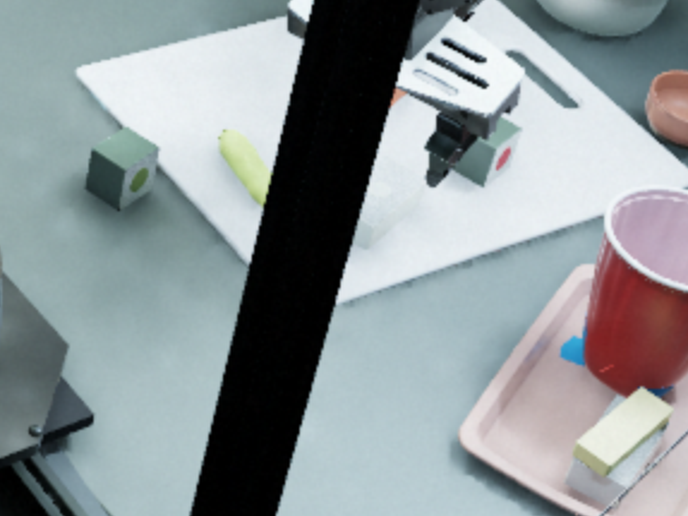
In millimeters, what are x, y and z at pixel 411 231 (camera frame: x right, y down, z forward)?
(45, -18, 1406)

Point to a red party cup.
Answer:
(648, 226)

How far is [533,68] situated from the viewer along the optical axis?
1596 mm

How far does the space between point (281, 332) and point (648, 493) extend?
701 mm

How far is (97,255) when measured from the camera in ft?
4.36

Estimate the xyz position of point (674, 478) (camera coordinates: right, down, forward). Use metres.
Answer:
(0.200, 0.134, 1.284)

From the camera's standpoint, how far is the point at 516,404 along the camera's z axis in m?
1.30

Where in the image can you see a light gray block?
[595, 481]

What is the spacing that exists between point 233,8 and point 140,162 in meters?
0.26

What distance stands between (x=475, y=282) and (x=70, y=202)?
0.892 feet

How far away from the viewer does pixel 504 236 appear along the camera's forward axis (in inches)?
56.04

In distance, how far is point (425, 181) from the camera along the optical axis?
141.5 cm

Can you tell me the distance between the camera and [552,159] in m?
1.50

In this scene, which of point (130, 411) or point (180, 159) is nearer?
point (130, 411)

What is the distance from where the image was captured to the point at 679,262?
1344 mm

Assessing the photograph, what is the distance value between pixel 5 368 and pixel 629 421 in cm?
37.2

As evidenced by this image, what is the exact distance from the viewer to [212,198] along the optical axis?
4.552 feet
